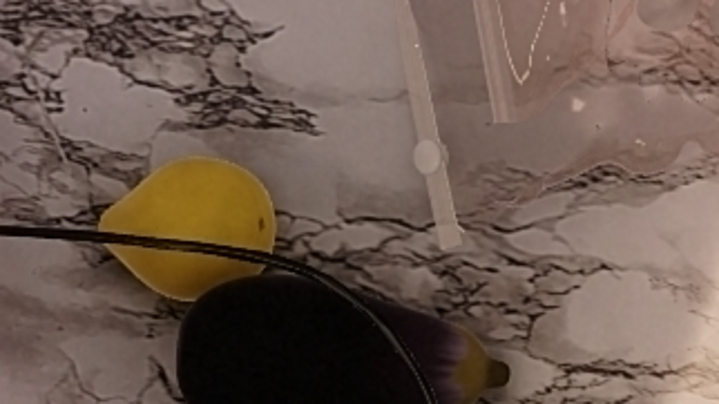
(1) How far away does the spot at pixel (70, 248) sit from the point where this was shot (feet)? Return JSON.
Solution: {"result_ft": 4.6}
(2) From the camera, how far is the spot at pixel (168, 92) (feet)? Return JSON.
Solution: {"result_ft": 4.7}
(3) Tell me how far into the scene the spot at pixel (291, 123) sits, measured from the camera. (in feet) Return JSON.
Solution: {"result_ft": 4.6}
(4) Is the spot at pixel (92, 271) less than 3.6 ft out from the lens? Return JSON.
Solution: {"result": false}
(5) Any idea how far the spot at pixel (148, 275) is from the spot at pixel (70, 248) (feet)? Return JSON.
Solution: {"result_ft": 0.2}
